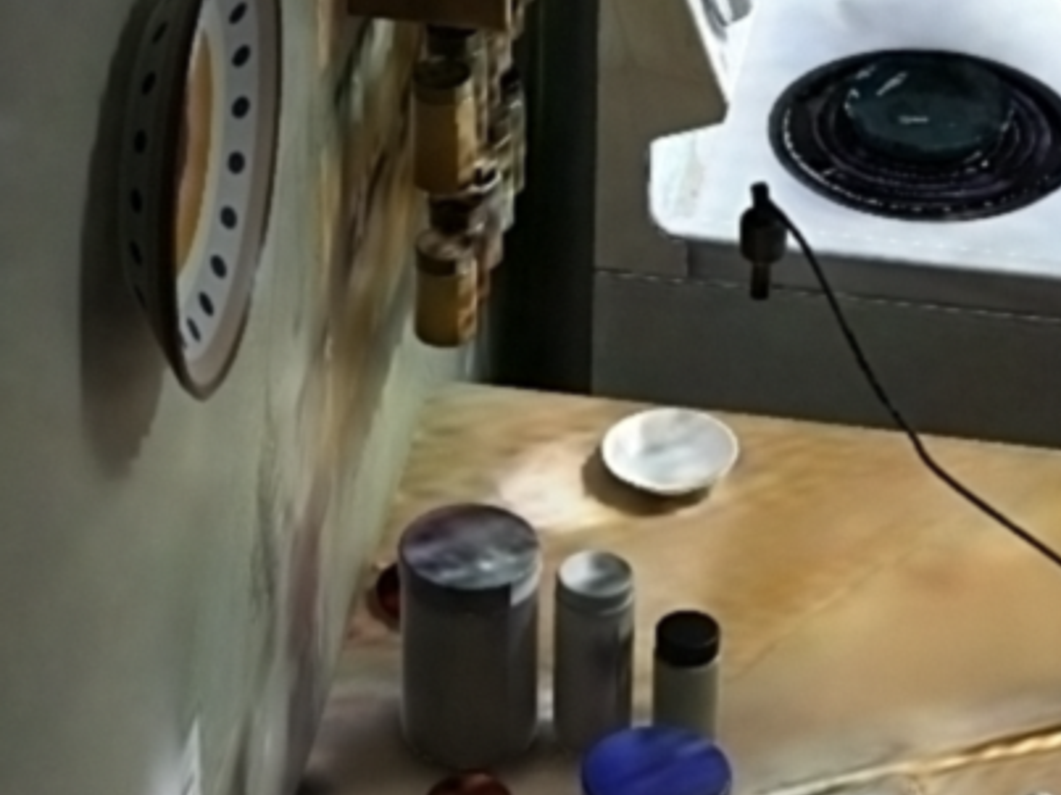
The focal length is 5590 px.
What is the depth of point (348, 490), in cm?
381.9
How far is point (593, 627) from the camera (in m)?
3.703
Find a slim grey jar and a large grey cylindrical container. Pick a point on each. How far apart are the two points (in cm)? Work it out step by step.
Slim grey jar: at (606, 656), depth ≈ 372.1 cm
Large grey cylindrical container: at (454, 648), depth ≈ 369.5 cm
Gap in the image plane ≈ 10.0 cm
Depth gap = 372.1 − 369.5 = 2.6 cm
Straight-line distance = √(gap in the image plane² + depth gap²) = √(10.0² + 2.6²) = 10.3 cm
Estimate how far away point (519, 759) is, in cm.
377.1
